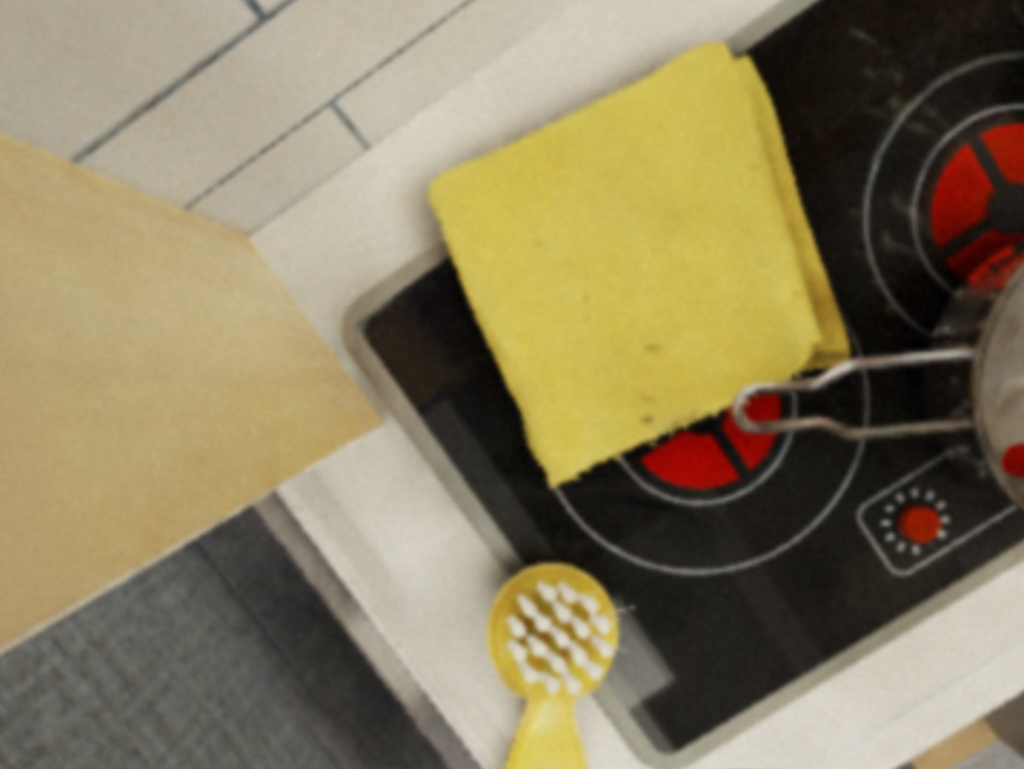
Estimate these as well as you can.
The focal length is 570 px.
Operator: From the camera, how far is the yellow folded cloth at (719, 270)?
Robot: 17.4 cm
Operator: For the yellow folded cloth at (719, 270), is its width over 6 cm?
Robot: yes
